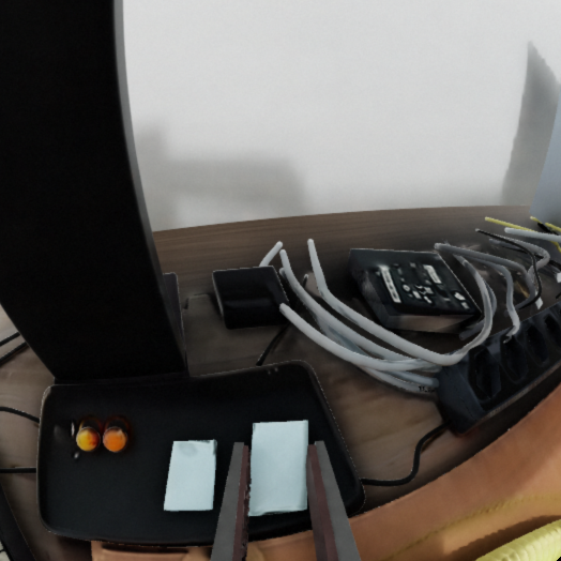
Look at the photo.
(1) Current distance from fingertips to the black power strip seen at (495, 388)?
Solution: ~134 millimetres
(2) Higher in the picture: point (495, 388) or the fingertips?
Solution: point (495, 388)
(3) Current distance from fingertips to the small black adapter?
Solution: ~111 millimetres
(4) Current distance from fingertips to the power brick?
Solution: ~145 millimetres
